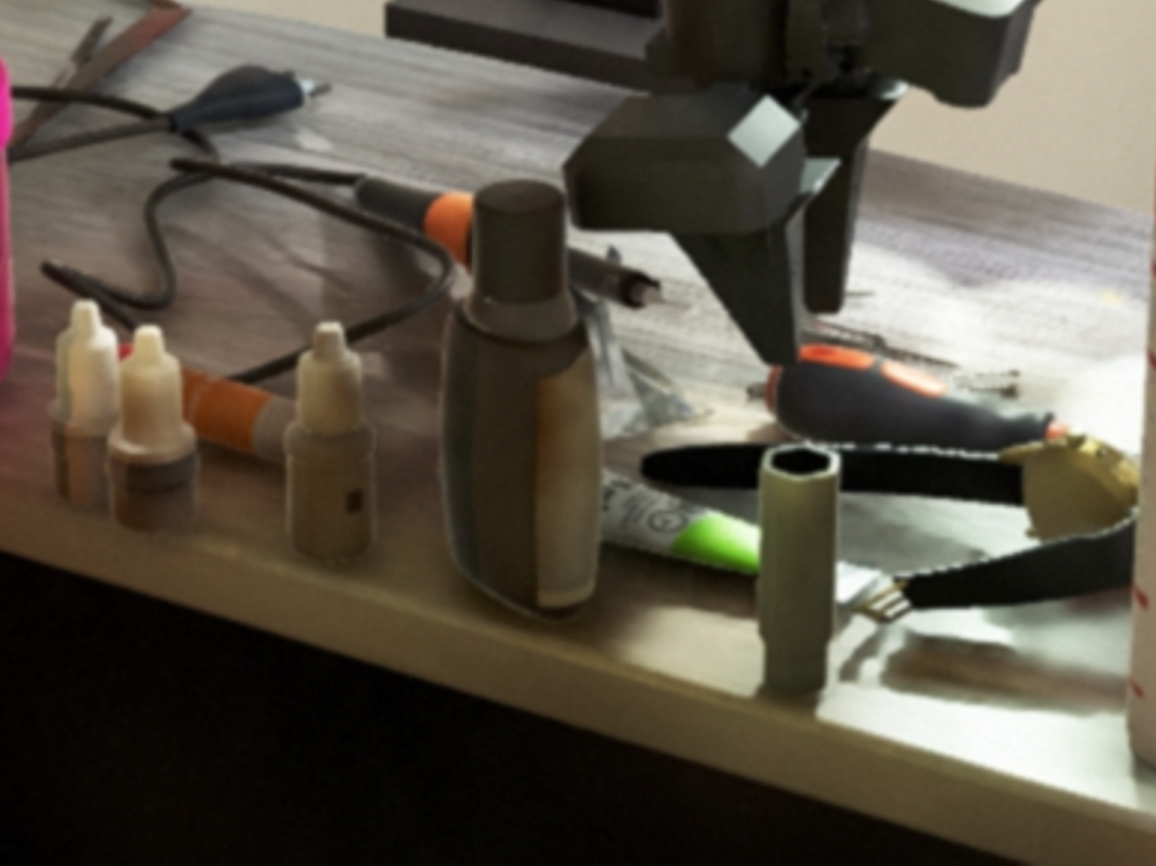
Q: Can you estimate how wide the hex socket tube seen at [805, 544] actually is?
1. 0.02 m
2. 0.01 m
A: 1.
Q: wondering how long the hex socket tube seen at [805, 544] is
1. 0.07 m
2. 0.03 m
A: 1.
Q: hey which is further back, the dropper bottle seen at [324, 494] or the black power cord seen at [255, 103]
1. the black power cord
2. the dropper bottle
A: 1.
Q: Measure the straight-line distance from the bottle seen at [524, 509] to the black power cord seen at [255, 103].
1. 1.78 m
2. 3.81 m
3. 0.39 m
4. 0.83 m
A: 3.
